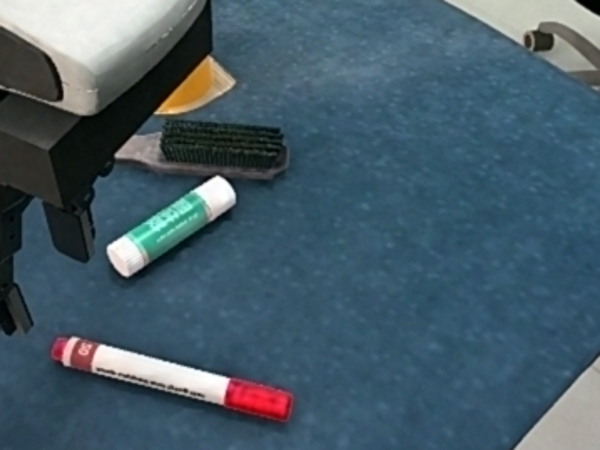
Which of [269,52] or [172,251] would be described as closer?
[172,251]

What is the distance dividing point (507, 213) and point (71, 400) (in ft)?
1.06

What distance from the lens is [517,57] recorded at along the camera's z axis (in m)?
0.69

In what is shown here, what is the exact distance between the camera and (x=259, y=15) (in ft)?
2.31

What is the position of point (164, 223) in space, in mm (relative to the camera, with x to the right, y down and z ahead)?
(-89, -2, 509)

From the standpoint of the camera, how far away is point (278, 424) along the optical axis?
449 mm

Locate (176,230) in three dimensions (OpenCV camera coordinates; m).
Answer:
(-0.082, 0.003, 0.511)

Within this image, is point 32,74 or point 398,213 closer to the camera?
point 32,74

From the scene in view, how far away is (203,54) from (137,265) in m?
0.24

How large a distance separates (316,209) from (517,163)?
0.17 m

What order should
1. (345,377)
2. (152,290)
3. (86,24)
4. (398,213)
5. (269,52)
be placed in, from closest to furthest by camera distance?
(86,24) → (345,377) → (152,290) → (398,213) → (269,52)

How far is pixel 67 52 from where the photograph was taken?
0.674ft

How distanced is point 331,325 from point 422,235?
0.333 feet

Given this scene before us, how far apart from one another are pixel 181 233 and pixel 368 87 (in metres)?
0.23

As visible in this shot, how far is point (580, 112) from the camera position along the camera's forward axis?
0.64m

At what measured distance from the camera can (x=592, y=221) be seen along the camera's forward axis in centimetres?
56.6

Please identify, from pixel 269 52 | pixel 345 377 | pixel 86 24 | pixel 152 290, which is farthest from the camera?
pixel 269 52

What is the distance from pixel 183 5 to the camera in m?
0.23

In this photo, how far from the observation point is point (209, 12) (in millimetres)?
273

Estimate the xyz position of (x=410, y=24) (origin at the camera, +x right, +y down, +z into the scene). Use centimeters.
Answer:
(10.2, -18.5, 71.0)

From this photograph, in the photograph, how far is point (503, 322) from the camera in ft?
1.66

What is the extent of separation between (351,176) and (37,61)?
387 mm

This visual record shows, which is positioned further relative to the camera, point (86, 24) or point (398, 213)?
point (398, 213)
